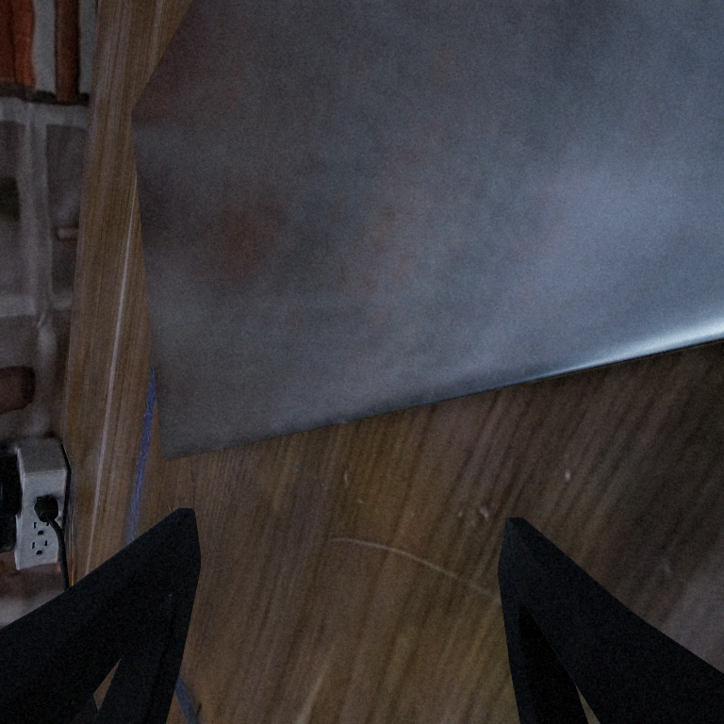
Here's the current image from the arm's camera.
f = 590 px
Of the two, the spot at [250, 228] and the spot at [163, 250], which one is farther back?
spot at [163, 250]
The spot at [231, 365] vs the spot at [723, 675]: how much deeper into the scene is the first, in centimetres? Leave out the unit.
21.9
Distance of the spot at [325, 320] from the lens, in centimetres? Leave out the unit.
21.7
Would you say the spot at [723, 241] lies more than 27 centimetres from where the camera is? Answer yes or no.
No
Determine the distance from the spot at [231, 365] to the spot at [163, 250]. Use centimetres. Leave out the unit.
11.2
